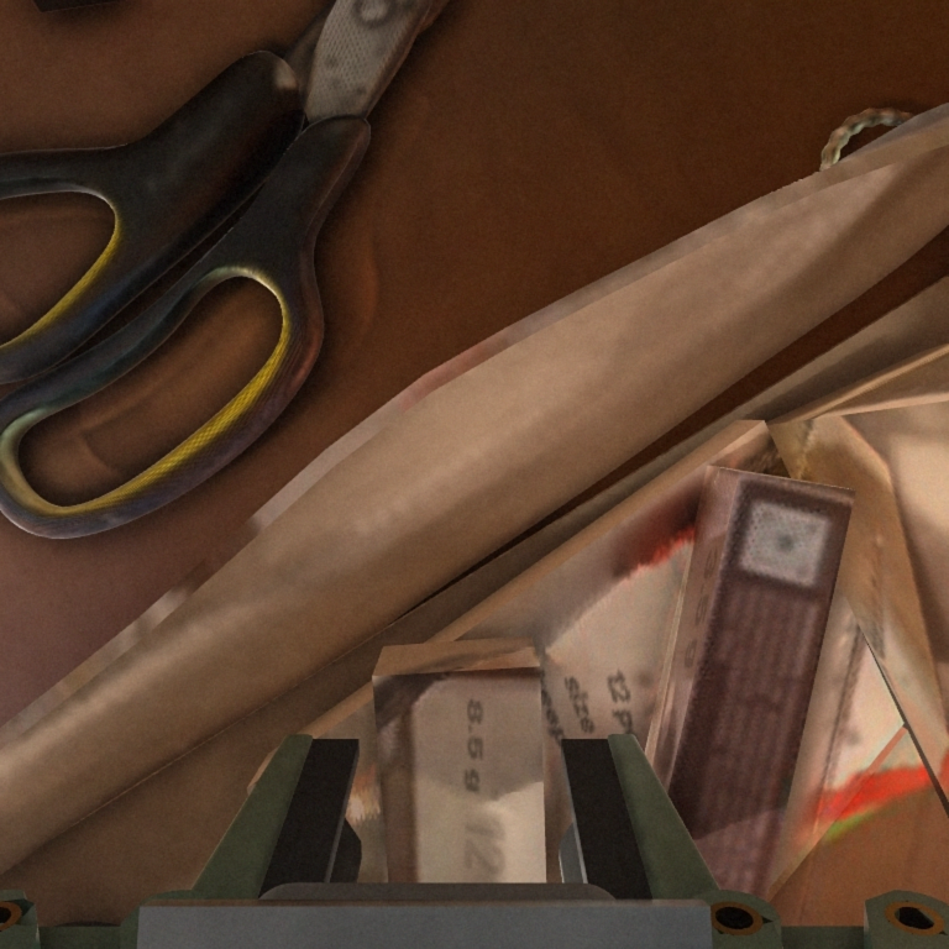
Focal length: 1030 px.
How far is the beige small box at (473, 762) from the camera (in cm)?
17.1
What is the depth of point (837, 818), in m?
0.20
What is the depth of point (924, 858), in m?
0.20
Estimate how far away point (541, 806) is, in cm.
16.9
